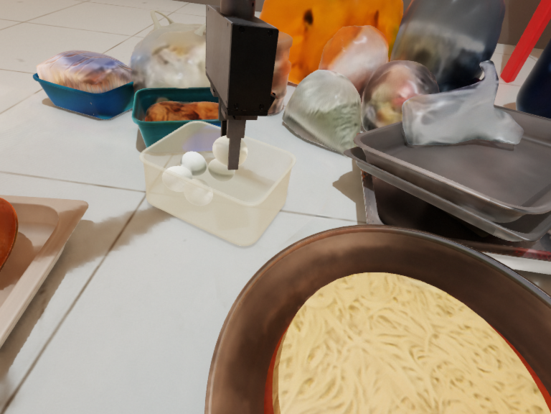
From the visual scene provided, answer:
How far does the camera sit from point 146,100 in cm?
65.9

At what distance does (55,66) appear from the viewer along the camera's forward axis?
642 millimetres

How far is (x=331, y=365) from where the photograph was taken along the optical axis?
29.4 centimetres

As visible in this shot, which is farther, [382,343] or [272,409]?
[382,343]

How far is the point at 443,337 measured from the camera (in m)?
0.324

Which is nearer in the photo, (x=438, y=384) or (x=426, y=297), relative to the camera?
(x=438, y=384)

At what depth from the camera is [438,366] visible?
11.94 inches

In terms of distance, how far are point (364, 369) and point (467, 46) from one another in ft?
2.575

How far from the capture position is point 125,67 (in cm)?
68.4

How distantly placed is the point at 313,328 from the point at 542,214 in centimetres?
36.1

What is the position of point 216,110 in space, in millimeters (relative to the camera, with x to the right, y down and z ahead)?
(-120, -195, 642)

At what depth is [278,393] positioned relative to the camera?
0.273 m

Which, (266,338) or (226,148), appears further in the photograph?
(226,148)

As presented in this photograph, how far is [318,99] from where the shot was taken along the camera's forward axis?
0.659m

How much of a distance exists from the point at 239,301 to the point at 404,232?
0.730ft

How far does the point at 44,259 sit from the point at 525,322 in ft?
1.760

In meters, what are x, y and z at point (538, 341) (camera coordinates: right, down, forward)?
(0.273, 0.139, 0.330)
